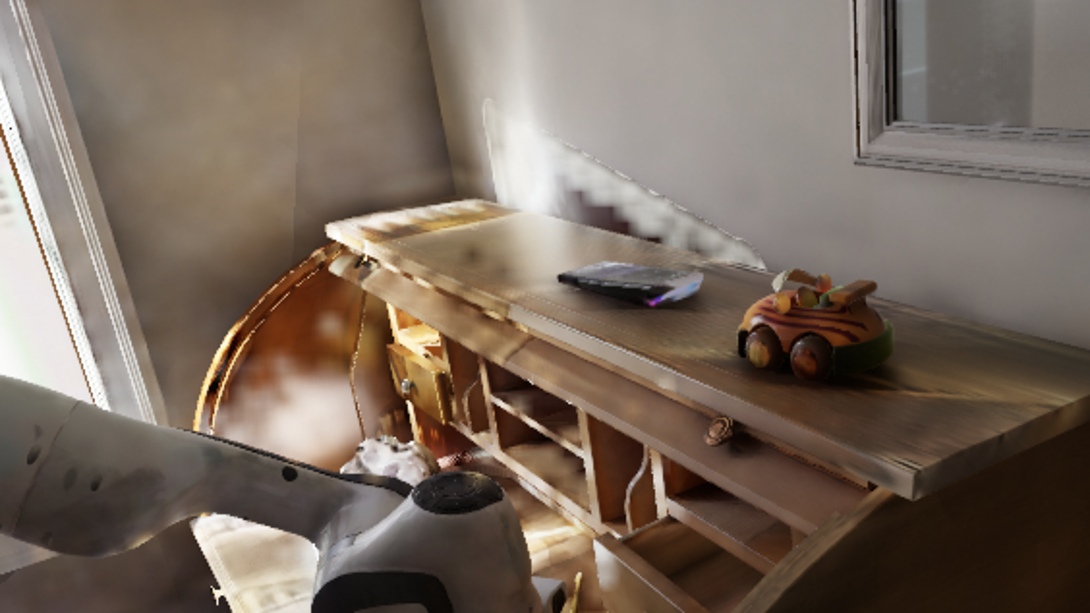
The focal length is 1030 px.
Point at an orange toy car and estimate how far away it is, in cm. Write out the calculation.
Position in the image: (851, 333)
Edges: (745, 315), (892, 339)
Apparent size = √((892 - 745)² + (339 - 315)²) = 149 px
Physical size ≈ 11.6 cm
Depth = focal length × physical size / apparent size = 1030 × 11.6 / 149 = 80.2 cm
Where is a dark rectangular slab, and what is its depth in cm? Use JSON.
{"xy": [603, 283], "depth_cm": 105.1}
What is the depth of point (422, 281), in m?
1.366
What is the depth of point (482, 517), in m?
0.795
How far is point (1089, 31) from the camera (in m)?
0.720
